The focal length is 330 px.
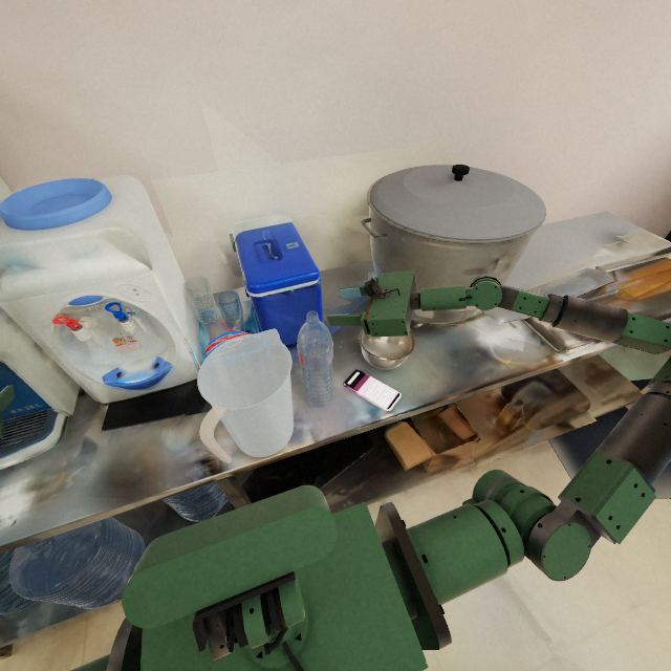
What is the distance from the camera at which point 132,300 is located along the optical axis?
0.762m

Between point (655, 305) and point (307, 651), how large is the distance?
1.485 meters

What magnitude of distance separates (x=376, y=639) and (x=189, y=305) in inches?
38.70

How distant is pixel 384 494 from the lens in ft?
4.676

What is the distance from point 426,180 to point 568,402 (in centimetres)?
132.4

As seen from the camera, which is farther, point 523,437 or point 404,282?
point 523,437

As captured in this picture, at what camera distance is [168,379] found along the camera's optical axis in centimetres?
95.4

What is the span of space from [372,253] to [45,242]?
0.845 metres

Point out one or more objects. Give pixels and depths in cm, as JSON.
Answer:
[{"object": "phone", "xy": [377, 394], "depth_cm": 95.5}, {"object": "translucent white pitcher", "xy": [237, 369], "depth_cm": 81.2}, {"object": "clear plastic water bottle", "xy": [319, 379], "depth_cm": 83.9}, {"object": "black slab", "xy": [165, 409], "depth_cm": 93.9}]

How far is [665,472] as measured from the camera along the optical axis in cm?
160.8

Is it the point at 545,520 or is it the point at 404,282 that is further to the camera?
the point at 404,282

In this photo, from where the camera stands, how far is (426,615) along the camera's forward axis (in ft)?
1.222

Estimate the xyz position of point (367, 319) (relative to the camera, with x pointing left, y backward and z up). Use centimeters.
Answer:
(-5.9, -60.4, 3.0)

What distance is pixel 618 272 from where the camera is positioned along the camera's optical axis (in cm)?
120.9

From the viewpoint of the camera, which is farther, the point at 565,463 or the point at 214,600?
the point at 565,463

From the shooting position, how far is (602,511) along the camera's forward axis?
410 mm

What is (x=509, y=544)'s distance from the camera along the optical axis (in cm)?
44.2

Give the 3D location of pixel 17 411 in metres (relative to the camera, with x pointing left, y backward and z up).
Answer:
(0.800, -0.821, -0.191)
